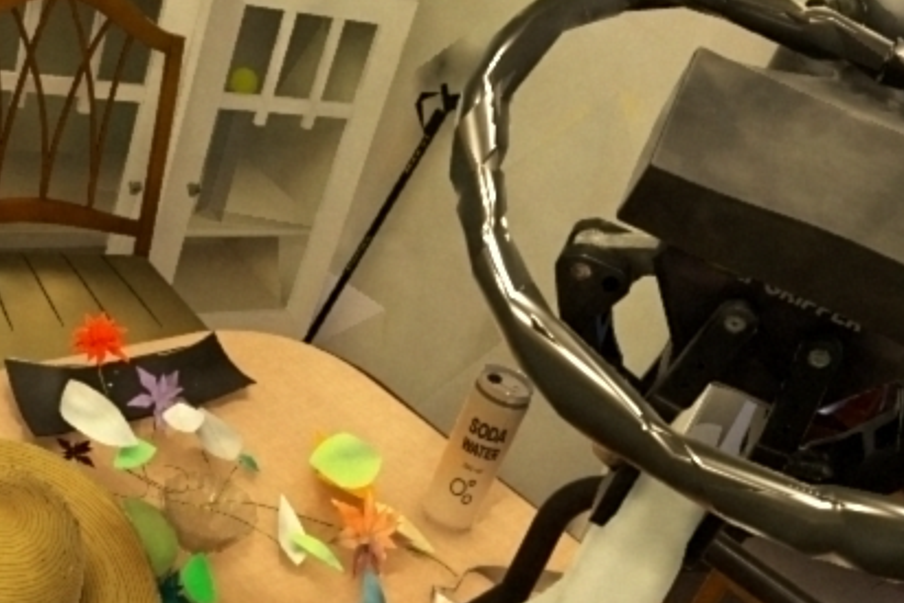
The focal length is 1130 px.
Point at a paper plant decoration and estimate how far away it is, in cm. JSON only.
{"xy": [218, 435], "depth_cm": 103.5}
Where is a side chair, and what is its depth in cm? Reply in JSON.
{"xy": [18, 321], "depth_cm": 178.3}
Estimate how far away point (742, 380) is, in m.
0.343
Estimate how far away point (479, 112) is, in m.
0.212
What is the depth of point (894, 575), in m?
0.145
